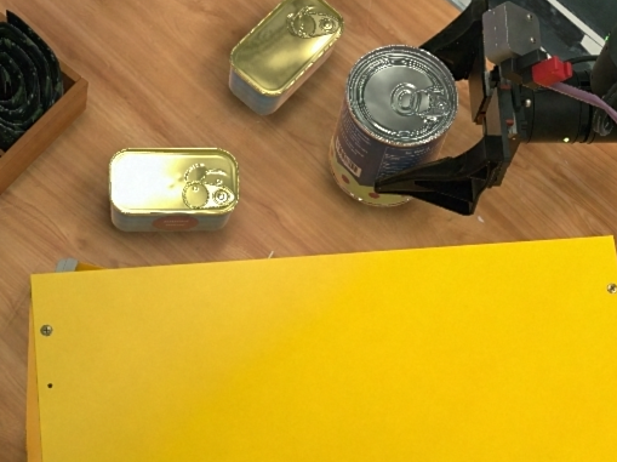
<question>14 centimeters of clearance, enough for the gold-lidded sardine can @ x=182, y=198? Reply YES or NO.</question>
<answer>YES</answer>
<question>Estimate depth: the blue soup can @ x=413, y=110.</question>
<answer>The distance between the lens and the blue soup can @ x=413, y=110 is 141 centimeters.</answer>
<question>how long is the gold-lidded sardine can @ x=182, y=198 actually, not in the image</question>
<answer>Judging from the image, the gold-lidded sardine can @ x=182, y=198 is about 10 centimeters long.</answer>
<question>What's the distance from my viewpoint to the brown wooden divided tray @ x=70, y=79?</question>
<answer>The brown wooden divided tray @ x=70, y=79 lies at roughly 144 centimeters from the camera.</answer>
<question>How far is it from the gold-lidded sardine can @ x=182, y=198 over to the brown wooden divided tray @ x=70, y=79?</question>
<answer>From the gold-lidded sardine can @ x=182, y=198 to the brown wooden divided tray @ x=70, y=79 it is 13 centimeters.</answer>
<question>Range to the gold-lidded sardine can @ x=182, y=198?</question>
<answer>The gold-lidded sardine can @ x=182, y=198 sits 142 centimeters from the camera.</answer>
